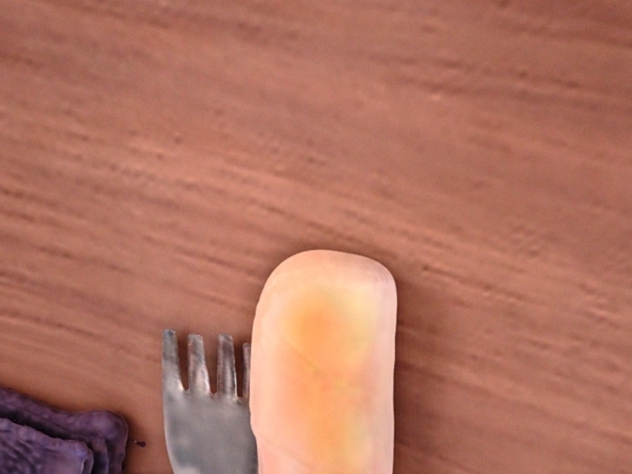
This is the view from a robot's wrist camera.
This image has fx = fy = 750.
The distance between the lens and pixel 367,355 is 15.7 cm.
For the yellow elongated food at pixel 323,342 versus pixel 52,407, the deeper object is pixel 52,407.
Pixel 382,356 lies at roughly 16.1 cm from the camera.
From the lens, pixel 290,320 is about 15.6 cm away.
The distance from the camera to pixel 343,463 is 16.1 cm.
